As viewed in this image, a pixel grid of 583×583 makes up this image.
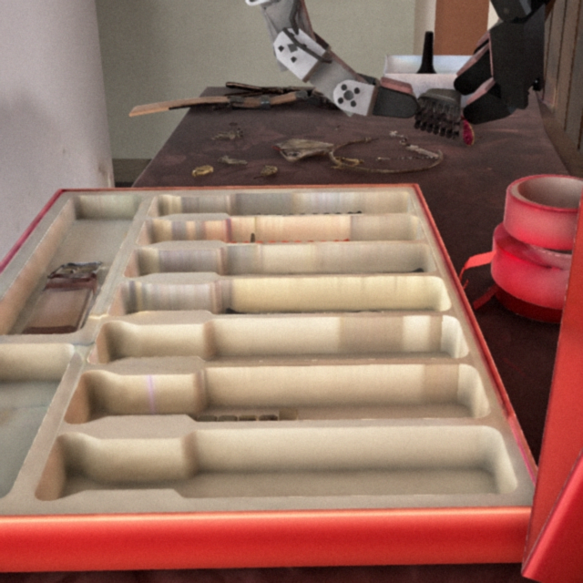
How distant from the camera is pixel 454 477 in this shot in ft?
1.062

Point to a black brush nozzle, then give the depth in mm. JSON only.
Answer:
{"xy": [434, 109], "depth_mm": 559}

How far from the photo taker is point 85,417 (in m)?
0.359

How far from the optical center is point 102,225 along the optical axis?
0.556 metres

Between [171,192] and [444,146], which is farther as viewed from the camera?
[444,146]

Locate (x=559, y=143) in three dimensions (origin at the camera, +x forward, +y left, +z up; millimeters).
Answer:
(712, -213, 118)

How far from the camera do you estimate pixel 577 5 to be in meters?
0.710

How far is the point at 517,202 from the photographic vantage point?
41.6 centimetres

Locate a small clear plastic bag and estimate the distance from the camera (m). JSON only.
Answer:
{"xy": [291, 152], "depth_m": 0.678}

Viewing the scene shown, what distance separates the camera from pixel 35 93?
7.614 ft

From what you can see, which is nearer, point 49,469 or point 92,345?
point 49,469

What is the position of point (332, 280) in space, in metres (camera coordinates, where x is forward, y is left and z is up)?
(0.441, -0.020, 0.006)

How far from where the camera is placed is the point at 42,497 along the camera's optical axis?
298 mm

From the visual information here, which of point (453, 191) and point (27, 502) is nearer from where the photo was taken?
point (27, 502)

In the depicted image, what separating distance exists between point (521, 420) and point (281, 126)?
461 millimetres

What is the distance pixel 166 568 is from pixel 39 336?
0.141 metres

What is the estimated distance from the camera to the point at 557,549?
0.812ft

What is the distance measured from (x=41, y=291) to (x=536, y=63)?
1.045 ft

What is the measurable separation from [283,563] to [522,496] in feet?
0.259
